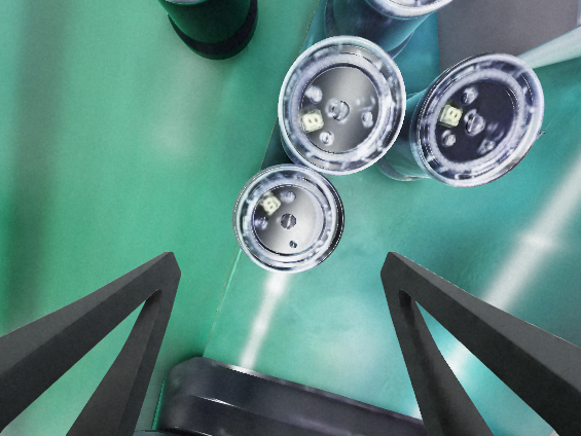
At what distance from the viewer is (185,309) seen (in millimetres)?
233

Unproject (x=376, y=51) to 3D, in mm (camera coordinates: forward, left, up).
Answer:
(119, -46, 89)

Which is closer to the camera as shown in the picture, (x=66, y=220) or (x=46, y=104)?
(x=46, y=104)

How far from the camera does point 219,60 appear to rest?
18.2 centimetres

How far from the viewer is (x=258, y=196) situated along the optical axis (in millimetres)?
134

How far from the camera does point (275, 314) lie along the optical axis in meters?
0.234

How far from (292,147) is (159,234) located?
16.9cm

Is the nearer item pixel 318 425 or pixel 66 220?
pixel 66 220

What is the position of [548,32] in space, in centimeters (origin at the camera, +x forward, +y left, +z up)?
(11.6, -13.0, 9.4)

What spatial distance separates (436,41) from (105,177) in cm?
31.3

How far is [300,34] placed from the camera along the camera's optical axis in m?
0.180

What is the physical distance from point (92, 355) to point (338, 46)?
0.383 meters

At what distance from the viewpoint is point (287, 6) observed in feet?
0.577

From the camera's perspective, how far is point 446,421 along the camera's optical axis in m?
0.063

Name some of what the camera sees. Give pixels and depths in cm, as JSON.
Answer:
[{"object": "short cylinder", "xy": [293, 225], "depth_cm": 14.0}]

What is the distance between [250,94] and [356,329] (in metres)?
0.262

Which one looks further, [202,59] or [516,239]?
[516,239]

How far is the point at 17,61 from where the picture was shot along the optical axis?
175 millimetres
